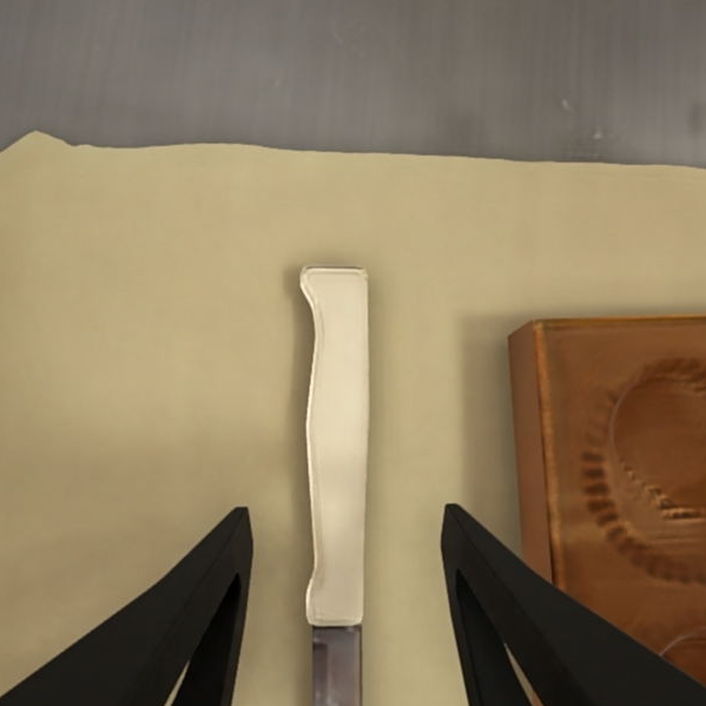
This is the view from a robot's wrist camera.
Given the spot at pixel (627, 349) and the spot at pixel (464, 330), return the one closer to the camera.
A: the spot at pixel (627, 349)
B: the spot at pixel (464, 330)
Answer: A
For this image, is the white handled knife near (343, 447) less than 0.3 meters away from the camera?
A: No
B: Yes
Answer: B
Which is the more distant of the spot at pixel (107, 485) and the spot at pixel (289, 118)?
A: the spot at pixel (107, 485)
B: the spot at pixel (289, 118)
Answer: B
Depth estimate for the spot at pixel (312, 602), please.
A: 0.071 meters
B: 0.024 meters
C: 0.120 meters
D: 0.041 meters
Answer: C
what depth is the spot at pixel (322, 479) at
A: 0.081 meters
B: 0.128 meters
Answer: B
What's the distance from my viewpoint to the spot at pixel (592, 218)?
A: 0.161 meters
B: 0.103 meters
C: 0.065 meters
Answer: A
How far are the white handled knife near (343, 447) and the spot at pixel (464, 330) from each other?
A: 0.029 meters
B: 0.209 meters
C: 0.108 meters
D: 0.056 meters
Answer: D
Between the spot at pixel (289, 118) and the spot at pixel (312, 602), what's the distance?
A: 0.104 meters
B: 0.157 meters
Answer: B
